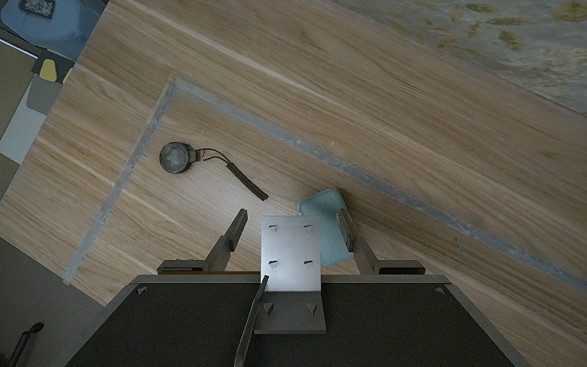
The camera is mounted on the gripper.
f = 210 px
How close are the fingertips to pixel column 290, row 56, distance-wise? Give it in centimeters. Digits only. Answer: 33.2
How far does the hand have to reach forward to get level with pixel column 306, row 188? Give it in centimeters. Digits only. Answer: 17.3
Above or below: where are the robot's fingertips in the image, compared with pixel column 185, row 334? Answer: Above
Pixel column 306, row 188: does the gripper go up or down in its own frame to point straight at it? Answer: down
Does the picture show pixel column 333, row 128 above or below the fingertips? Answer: Above
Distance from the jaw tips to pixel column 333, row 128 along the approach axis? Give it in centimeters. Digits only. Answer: 20.9
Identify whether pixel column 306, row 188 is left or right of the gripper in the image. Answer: right
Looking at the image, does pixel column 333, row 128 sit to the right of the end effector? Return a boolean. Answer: True
